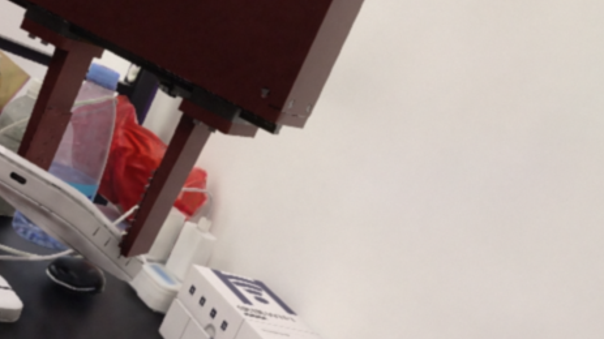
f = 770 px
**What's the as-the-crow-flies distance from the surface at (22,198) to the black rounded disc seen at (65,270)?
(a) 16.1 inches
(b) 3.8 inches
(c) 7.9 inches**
(a)

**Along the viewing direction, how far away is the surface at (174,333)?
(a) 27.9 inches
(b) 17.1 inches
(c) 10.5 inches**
(a)

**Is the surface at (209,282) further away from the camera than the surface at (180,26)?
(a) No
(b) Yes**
(b)

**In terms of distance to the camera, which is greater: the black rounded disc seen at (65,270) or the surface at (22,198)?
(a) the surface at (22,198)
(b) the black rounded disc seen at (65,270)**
(b)

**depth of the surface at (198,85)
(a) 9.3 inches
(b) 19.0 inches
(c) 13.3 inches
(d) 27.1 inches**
(c)

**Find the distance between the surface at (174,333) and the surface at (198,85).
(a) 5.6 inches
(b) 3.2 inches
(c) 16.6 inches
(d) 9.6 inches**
(c)

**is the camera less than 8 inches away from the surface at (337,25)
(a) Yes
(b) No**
(b)

